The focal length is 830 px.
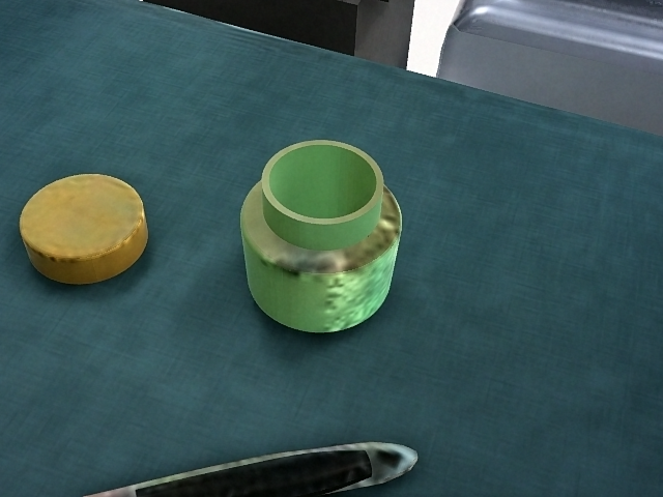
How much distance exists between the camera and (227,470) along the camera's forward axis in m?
0.252

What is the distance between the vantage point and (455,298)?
32.0 centimetres

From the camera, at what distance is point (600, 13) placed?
53.8 centimetres

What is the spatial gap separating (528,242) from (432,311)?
57 millimetres

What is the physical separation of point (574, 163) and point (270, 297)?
165 millimetres

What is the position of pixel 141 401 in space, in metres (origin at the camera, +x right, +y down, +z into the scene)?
(-0.065, 0.053, 0.285)

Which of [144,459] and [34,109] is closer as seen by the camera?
[144,459]

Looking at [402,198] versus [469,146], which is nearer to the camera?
[402,198]

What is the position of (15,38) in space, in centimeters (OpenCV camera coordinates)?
(-16.2, -10.7, 42.5)

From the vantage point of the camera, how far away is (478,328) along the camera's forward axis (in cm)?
31.1

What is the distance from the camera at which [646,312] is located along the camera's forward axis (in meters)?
0.319

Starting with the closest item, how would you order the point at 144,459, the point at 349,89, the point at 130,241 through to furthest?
1. the point at 144,459
2. the point at 130,241
3. the point at 349,89

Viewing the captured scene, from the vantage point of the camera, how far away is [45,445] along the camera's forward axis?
0.273 m

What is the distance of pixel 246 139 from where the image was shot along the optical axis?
379 mm

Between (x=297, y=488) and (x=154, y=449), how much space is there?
0.053m

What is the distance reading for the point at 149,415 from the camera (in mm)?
282

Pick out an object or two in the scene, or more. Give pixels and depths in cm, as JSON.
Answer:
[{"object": "green jar", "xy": [313, 200], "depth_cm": 31.7}]

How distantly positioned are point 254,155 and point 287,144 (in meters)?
0.017
